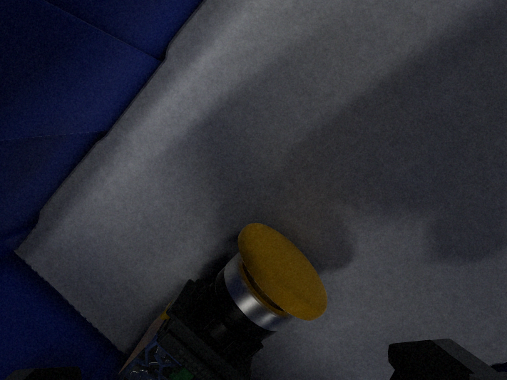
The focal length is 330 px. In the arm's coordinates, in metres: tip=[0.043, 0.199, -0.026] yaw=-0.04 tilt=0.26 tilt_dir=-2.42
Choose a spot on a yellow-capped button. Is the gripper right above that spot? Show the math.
Yellow-capped button: pixel (235, 316)
Spot straight below the gripper: (247, 323)
Offset right in the image ≈ -0.004 m
Offset up in the image ≈ 0.002 m
Image right, in the arm's axes = (cos(yaw), sin(yaw)) = (cos(-0.04), sin(-0.04)) = (0.999, -0.040)
Image up, in the arm's axes = (-sin(yaw), cos(yaw)) = (0.040, 0.999)
Move = offset right × image right + offset up × image up = -0.004 × (0.999, -0.040) + 0.002 × (0.040, 0.999) = (-0.004, 0.002) m
Target = tip + move = (0.043, 0.199) + (-0.004, 0.002) = (0.039, 0.201) m
Distance to move = √((-0.004)² + 0.002²) = 0.004 m
Lined up (within 0.02 m)? 0.004 < 0.02, so yes
